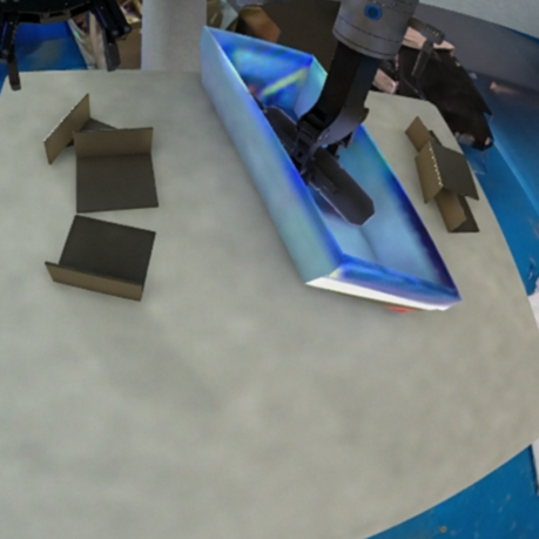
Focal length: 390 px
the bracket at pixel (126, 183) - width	79 mm.
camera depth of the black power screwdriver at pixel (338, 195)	362 mm.
